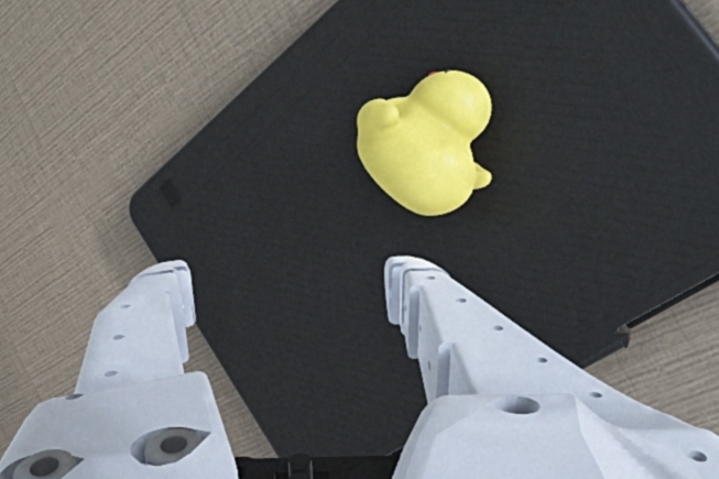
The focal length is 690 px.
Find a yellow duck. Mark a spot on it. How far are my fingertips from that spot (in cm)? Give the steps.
Where the fingertips would meet: pixel (316, 273), depth: about 13.5 cm
Yellow duck: pixel (436, 147), depth: about 14.1 cm
Forward = object depth - fingertip depth = 14.1 - 13.5 = 0.6 cm
Right of the fingertips: about 2.4 cm
Down from the fingertips: about -2.5 cm
Distance = sqrt(forward^2 + right^2 + down^2) = sqrt(0.6^2 + 2.4^2 + (-2.5)^2) = 3.5 cm
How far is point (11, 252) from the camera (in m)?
0.27
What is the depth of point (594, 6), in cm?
15.1
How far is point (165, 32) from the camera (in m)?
0.22
